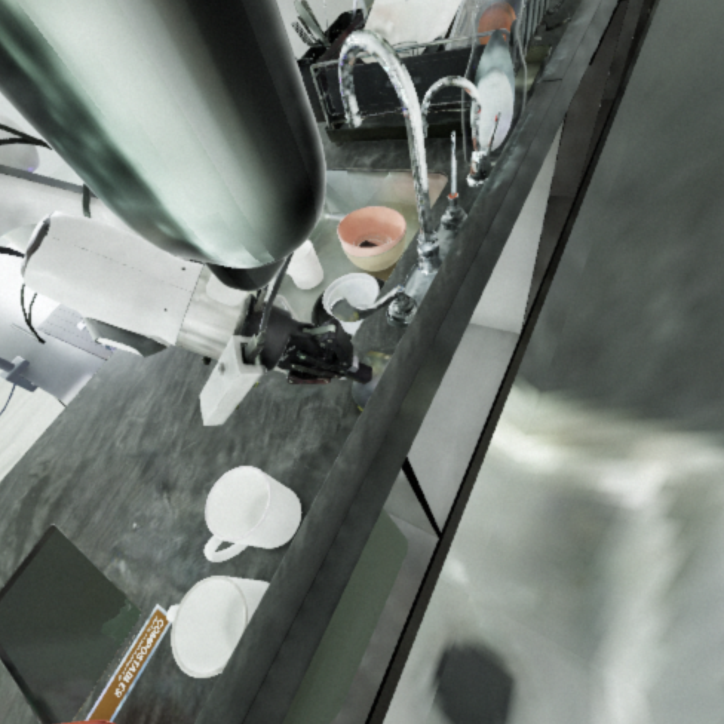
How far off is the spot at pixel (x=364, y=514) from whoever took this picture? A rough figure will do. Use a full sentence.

From where the picture was taken, the spot at pixel (x=364, y=514) is about 36 cm away.

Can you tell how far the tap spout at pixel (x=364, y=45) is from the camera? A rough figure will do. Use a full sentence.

The tap spout at pixel (x=364, y=45) is at a depth of 41 cm.

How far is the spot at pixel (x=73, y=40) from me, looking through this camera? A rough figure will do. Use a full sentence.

The spot at pixel (x=73, y=40) is at a depth of 12 cm.

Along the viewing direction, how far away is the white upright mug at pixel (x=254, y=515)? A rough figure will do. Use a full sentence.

The distance between the lens and the white upright mug at pixel (x=254, y=515) is 44 cm.

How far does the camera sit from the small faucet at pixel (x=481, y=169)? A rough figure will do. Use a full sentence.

Seen from the camera, the small faucet at pixel (x=481, y=169) lies at a depth of 68 cm.

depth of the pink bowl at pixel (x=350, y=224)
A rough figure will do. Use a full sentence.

The pink bowl at pixel (x=350, y=224) has a depth from the camera of 85 cm.

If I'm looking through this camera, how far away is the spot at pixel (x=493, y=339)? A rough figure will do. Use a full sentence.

The spot at pixel (x=493, y=339) sits 138 cm from the camera.

